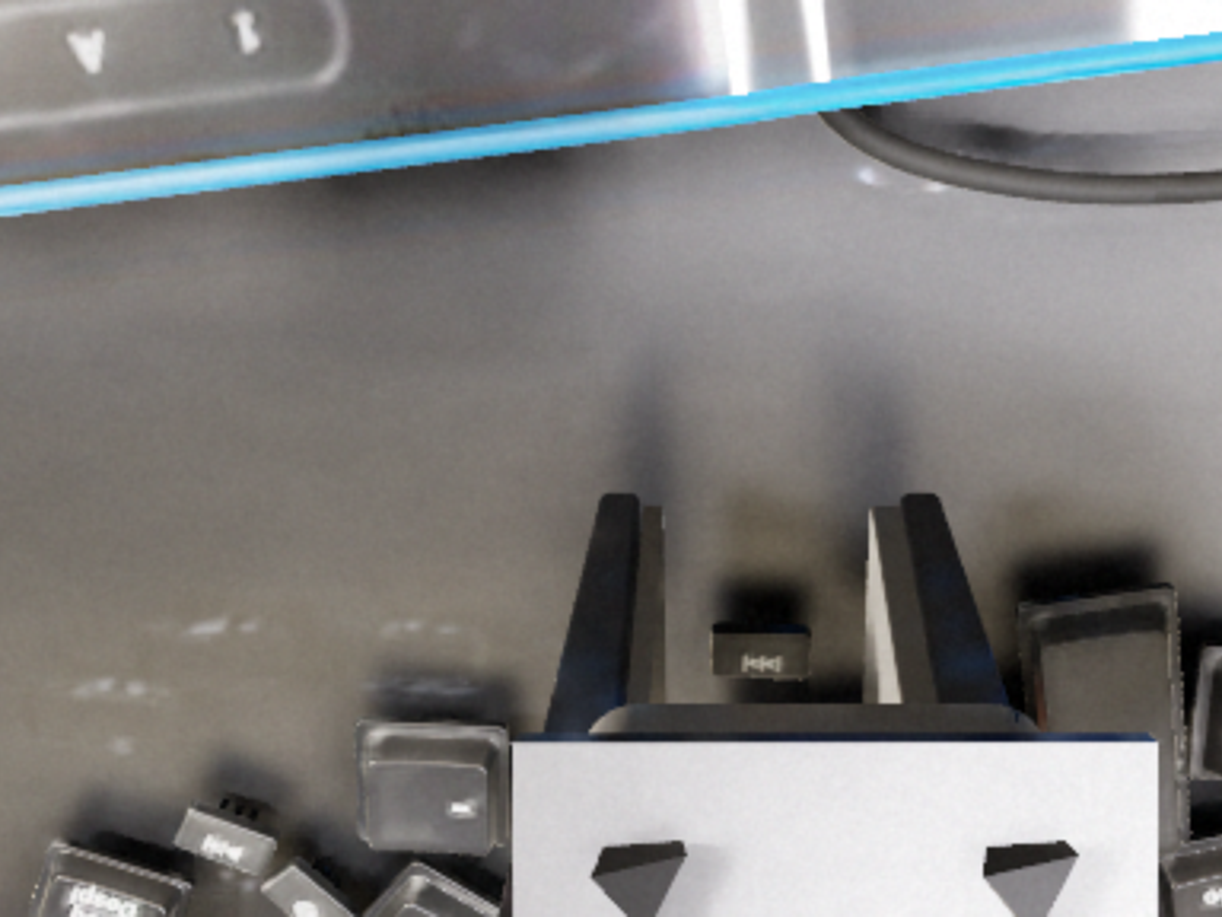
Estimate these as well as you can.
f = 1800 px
the small keycap @ <730, 657> major axis length: 1 centimetre.
nearer item, the small keycap @ <730, 657> vs the black keyboard cord: The black keyboard cord.
